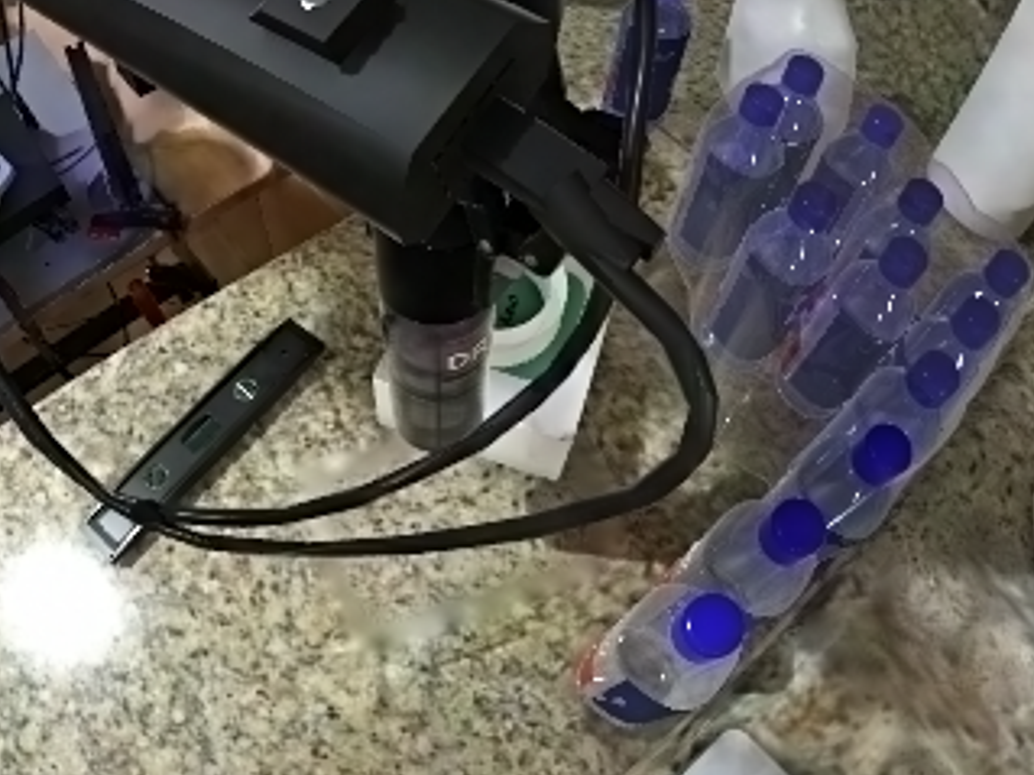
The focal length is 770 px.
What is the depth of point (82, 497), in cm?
51.4
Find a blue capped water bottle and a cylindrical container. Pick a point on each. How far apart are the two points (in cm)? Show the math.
Blue capped water bottle: at (620, 685), depth ≈ 36.3 cm
Cylindrical container: at (429, 384), depth ≈ 35.2 cm
Gap across the image ≈ 18.5 cm
Depth gap = 36.3 - 35.2 = 1.1 cm
Distance = sqrt(gap across the image^2 + depth gap^2) = sqrt(18.5^2 + 1.1^2) = 18.5 cm
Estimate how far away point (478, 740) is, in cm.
43.7
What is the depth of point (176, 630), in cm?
46.7
